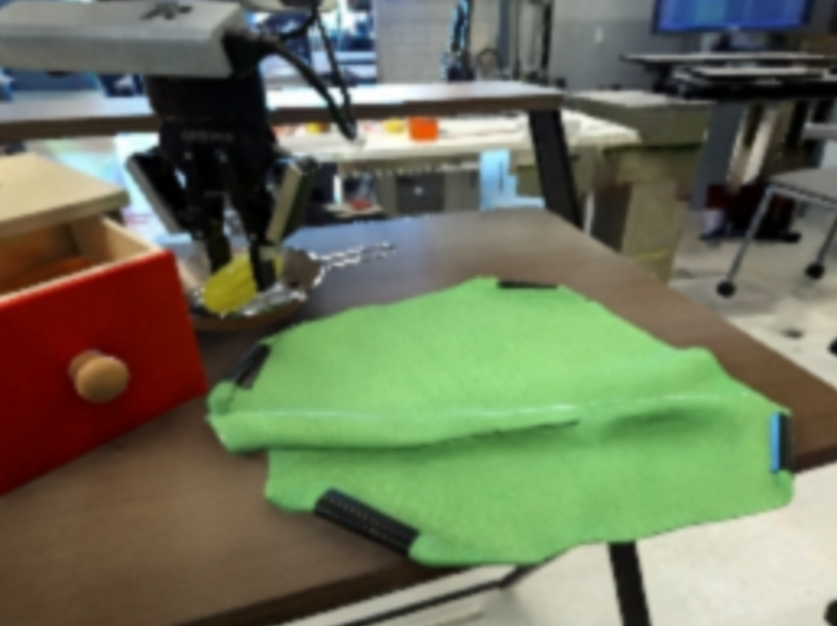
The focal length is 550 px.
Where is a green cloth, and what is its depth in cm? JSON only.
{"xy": [556, 433], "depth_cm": 29.7}
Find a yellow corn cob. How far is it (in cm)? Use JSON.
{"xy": [231, 280], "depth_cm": 40.0}
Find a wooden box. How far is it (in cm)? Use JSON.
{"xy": [40, 400], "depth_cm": 26.4}
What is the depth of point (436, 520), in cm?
25.2
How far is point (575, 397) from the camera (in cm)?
33.2
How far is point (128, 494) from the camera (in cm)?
26.9
